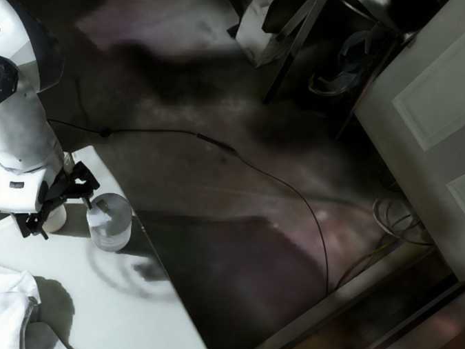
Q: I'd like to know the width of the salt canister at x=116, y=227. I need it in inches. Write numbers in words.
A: three inches
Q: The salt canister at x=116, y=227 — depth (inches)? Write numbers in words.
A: thirty-five inches
